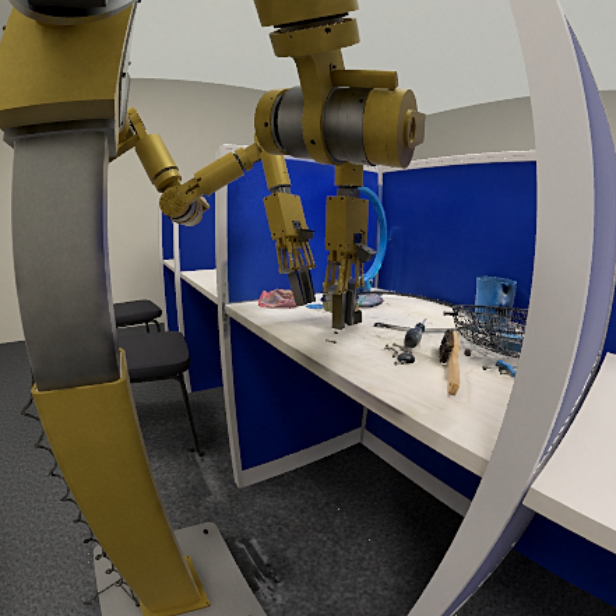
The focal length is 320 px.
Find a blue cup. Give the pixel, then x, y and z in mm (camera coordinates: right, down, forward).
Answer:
[489,296], at (462, -28, 732)

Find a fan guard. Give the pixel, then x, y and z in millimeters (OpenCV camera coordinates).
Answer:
[492,345], at (388, 79, 599)

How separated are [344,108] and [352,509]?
1.209 metres

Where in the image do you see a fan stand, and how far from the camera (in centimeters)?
[383, 225], 101.8 centimeters

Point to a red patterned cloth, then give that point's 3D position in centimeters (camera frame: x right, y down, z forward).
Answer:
(281, 299), at (-7.5, -2.4, 91.1)

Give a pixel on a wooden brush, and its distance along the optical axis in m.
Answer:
(453, 384), 0.411 m

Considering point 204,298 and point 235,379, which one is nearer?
point 235,379

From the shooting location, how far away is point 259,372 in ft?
3.457

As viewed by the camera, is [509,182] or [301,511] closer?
[509,182]

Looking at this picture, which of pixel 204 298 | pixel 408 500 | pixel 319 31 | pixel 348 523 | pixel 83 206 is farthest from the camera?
pixel 204 298

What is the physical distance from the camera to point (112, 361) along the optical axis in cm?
40.8

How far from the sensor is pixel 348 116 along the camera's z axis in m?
0.229

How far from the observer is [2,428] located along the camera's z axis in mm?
1130

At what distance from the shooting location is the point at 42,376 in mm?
347

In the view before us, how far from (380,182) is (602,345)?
931 mm

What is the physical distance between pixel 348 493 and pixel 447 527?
0.406m

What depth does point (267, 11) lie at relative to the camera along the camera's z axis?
166 mm

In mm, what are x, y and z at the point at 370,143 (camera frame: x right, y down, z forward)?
(52, -134, 236)

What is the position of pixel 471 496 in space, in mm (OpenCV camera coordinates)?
(580, 664, 903)

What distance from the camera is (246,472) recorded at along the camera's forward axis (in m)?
1.113

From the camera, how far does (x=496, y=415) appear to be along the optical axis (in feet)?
1.181

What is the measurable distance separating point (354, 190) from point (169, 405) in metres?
1.629
